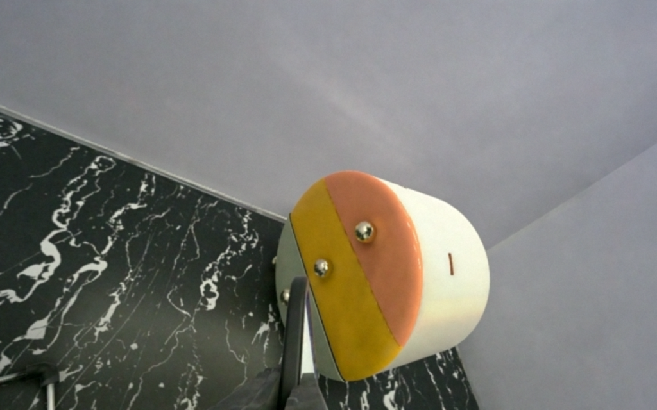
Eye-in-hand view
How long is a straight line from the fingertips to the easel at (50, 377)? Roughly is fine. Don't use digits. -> Twenty-eight centimetres
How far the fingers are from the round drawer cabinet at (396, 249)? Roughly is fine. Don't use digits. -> Twenty centimetres
